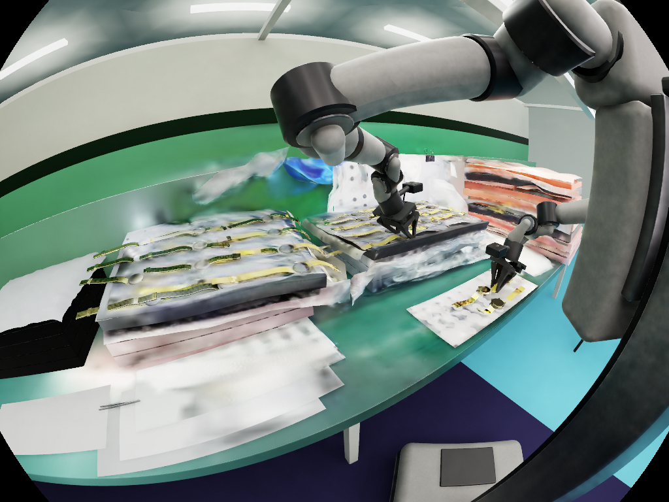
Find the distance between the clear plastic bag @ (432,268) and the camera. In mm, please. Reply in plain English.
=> Roughly 711 millimeters from the viewpoint.
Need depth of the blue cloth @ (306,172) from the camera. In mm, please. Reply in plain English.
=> The camera is 788 millimeters from the blue cloth @ (306,172).
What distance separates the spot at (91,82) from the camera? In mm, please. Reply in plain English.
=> That's 454 millimeters.
